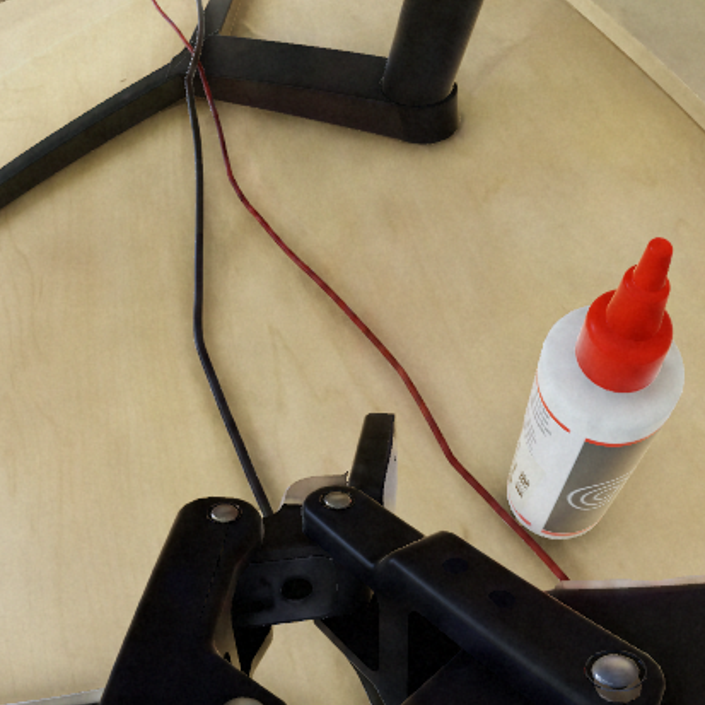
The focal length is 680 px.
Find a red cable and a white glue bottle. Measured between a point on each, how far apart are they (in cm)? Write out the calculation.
Red cable: pixel (519, 528), depth ≈ 25.1 cm
White glue bottle: pixel (560, 466), depth ≈ 19.9 cm
Gap across the image ≈ 3.7 cm
Depth gap = 25.1 − 19.9 = 5.2 cm
Straight-line distance = √(gap across the image² + depth gap²) = √(3.7² + 5.2²) = 6.4 cm
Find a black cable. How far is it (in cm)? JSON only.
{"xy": [263, 506], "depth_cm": 25.3}
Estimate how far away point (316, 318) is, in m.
0.313
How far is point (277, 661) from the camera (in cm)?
22.2
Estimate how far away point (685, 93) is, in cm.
41.1
